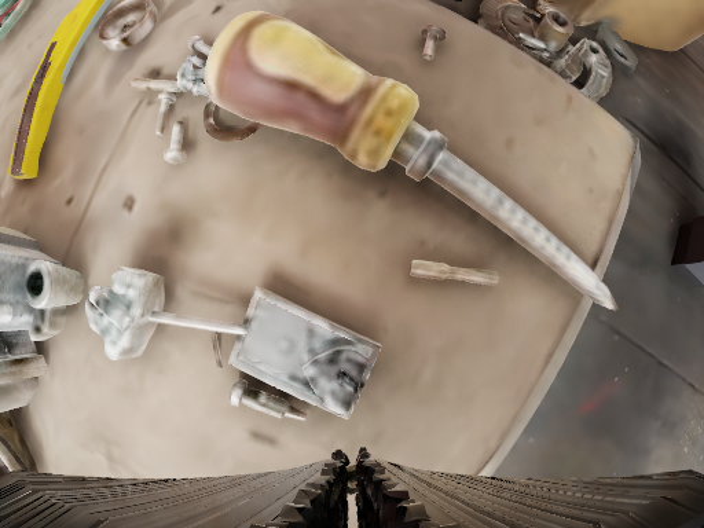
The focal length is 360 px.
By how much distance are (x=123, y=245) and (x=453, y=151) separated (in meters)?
0.113

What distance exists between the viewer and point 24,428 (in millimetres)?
99

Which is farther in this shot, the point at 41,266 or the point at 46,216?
the point at 46,216

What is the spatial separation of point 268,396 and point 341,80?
0.087m

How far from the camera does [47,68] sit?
10.3cm

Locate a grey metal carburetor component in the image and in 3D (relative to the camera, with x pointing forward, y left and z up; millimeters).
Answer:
(285, 362), at (97, 18, -27)

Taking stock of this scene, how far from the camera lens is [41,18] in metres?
0.120

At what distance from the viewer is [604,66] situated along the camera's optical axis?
20.9 centimetres

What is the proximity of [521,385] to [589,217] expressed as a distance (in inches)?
2.42

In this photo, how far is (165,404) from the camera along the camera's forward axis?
0.101m

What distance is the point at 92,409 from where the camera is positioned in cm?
10.0

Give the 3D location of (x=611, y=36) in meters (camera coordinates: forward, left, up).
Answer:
(0.216, -0.226, 0.198)

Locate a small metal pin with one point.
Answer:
(436, 274)

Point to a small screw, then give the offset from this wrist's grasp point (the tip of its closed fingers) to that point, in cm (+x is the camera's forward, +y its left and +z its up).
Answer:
(435, 33), offset (2.9, -2.9, 13.3)

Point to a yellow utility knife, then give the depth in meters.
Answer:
[63, 36], 0.106 meters

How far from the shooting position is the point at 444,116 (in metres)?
0.110

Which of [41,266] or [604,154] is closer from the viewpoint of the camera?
[41,266]

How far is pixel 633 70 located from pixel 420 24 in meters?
0.252

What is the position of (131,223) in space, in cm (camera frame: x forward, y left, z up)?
(10.7, 7.5, 1.4)

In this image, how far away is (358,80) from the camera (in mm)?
83
